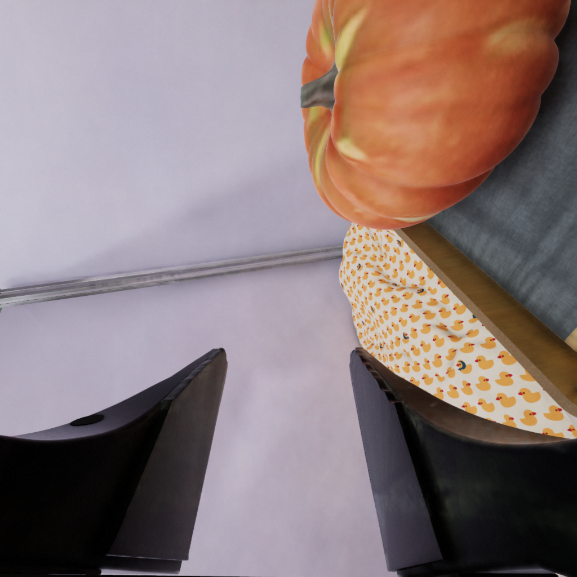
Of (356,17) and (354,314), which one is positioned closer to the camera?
(356,17)

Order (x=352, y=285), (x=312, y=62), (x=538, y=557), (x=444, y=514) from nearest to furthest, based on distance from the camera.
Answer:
(x=538, y=557), (x=444, y=514), (x=312, y=62), (x=352, y=285)

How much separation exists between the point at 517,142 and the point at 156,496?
26.4cm

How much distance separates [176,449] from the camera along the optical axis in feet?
0.293

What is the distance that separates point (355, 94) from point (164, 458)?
0.683 ft

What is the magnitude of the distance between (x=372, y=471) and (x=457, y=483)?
2.44 inches

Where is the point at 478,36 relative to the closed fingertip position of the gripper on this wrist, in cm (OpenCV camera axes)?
(10.0, -15.8, 1.3)

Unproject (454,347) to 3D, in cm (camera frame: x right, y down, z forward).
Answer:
(20.7, 7.3, 36.7)

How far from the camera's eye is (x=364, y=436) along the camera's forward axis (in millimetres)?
121

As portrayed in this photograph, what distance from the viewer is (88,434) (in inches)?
2.31

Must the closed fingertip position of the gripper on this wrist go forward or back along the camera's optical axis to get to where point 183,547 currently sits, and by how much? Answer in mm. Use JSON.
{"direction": "back", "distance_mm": 45}

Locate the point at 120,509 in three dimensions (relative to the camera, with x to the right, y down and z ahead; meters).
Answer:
(-0.036, 0.048, 0.064)

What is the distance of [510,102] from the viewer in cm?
16.9

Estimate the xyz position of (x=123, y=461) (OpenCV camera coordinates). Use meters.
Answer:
(-0.037, 0.039, 0.067)

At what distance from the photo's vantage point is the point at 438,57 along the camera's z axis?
15.6 centimetres

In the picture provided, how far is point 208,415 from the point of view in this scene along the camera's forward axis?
121mm

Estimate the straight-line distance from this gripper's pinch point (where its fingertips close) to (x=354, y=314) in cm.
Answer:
53.2

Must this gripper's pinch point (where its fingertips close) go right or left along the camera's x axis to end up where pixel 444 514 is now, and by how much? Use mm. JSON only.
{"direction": "right", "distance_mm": 34}

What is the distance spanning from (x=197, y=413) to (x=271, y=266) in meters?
0.674

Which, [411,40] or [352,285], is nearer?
[411,40]

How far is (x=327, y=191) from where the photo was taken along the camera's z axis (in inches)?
10.42

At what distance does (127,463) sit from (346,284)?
0.554m

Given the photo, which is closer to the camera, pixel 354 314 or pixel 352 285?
pixel 352 285

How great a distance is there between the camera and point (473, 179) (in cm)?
21.6

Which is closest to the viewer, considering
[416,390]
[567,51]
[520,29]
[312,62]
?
[416,390]

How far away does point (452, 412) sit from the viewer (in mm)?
75

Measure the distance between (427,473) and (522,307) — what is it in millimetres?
247
